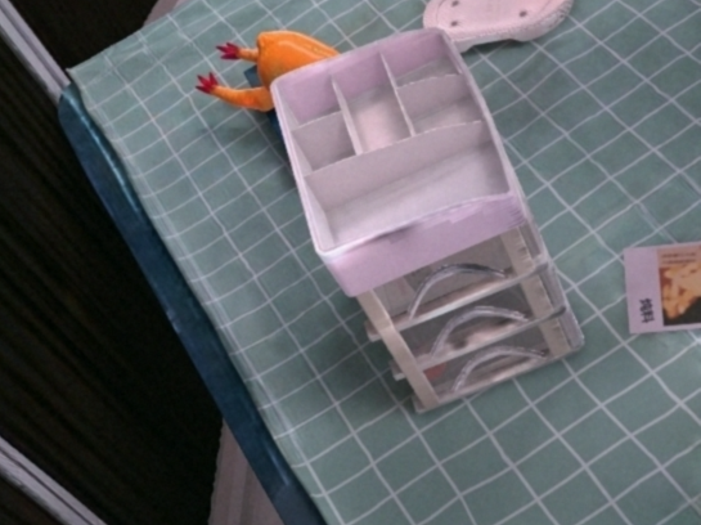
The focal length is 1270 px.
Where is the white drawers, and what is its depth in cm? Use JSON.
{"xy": [401, 125], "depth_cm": 106.4}
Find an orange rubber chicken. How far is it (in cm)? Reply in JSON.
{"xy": [290, 53], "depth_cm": 133.0}
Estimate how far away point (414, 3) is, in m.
1.438
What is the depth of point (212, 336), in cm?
127.5
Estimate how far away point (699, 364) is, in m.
1.042
